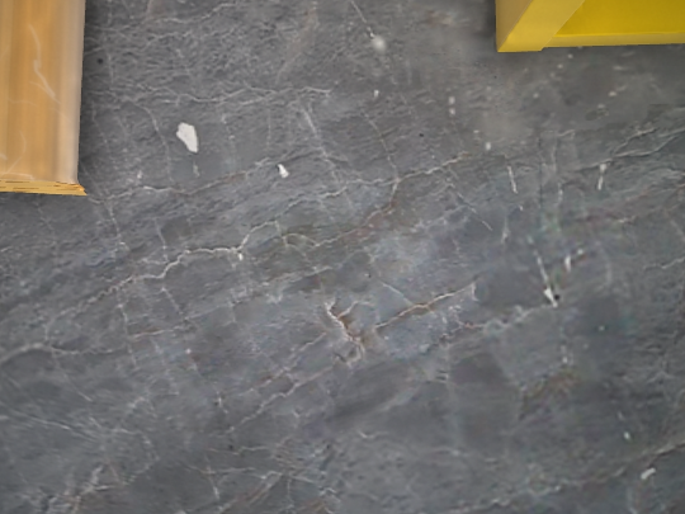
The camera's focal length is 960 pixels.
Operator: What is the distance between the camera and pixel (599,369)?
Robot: ~32.8 centimeters
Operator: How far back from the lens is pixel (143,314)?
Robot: ~32.9 centimeters
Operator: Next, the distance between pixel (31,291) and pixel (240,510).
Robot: ~10.4 centimeters
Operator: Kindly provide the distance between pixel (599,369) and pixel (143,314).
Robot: ~15.7 centimeters
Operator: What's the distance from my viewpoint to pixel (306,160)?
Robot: ~32.9 centimeters
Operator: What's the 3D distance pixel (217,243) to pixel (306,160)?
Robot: ~4.2 centimeters
